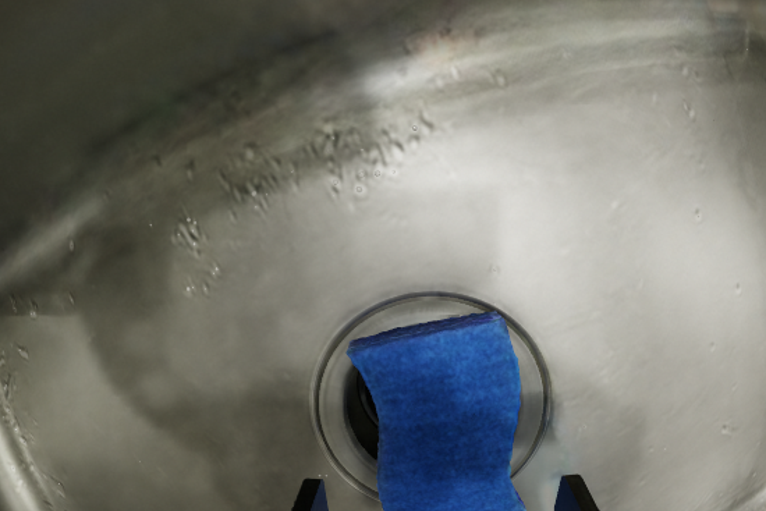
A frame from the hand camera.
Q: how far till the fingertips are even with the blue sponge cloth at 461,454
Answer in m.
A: ~0.023 m
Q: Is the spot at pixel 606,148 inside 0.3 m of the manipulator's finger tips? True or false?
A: true
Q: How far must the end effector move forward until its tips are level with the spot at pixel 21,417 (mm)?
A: ~29 mm
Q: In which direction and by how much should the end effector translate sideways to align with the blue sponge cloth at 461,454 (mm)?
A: right: 10 mm
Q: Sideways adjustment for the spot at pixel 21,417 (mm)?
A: left: 311 mm
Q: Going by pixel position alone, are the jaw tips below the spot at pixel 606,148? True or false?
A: true
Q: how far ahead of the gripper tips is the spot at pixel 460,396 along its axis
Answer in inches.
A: ~1.0 in
